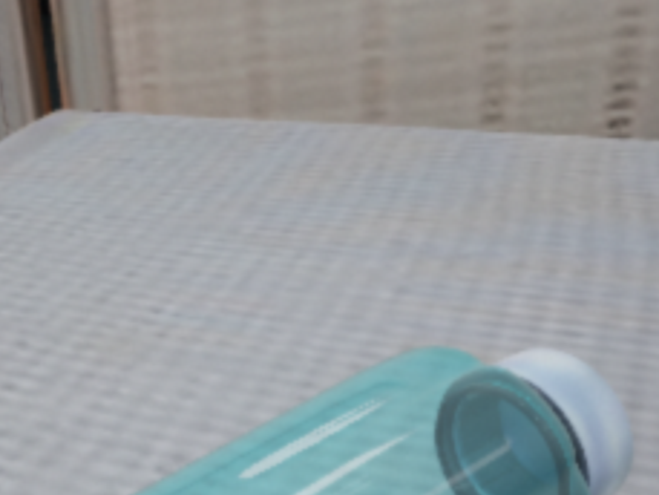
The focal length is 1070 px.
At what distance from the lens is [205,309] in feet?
1.226

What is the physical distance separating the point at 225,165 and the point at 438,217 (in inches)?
4.61

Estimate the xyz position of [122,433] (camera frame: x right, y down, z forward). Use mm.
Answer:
(-59, 53, 300)

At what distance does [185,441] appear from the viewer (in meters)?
0.296

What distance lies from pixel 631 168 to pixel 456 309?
0.164 metres

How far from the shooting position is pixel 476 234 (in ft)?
1.420

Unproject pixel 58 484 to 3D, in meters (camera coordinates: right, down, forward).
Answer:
(-0.072, 0.063, 0.276)

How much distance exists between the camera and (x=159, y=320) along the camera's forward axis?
36.6 centimetres

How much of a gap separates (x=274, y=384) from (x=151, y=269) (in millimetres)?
101

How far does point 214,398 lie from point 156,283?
0.286 feet

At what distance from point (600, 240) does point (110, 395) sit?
0.204 metres

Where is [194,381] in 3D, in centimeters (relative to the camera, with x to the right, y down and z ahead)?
(-4.2, 4.1, 32.8)

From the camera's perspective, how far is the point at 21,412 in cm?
31.0

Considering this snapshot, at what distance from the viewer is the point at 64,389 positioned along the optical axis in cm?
32.2

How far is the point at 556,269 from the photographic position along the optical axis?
15.83 inches

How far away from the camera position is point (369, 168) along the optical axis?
1.663 ft

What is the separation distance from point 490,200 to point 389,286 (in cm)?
9.5

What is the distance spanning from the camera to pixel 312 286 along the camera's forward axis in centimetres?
39.0
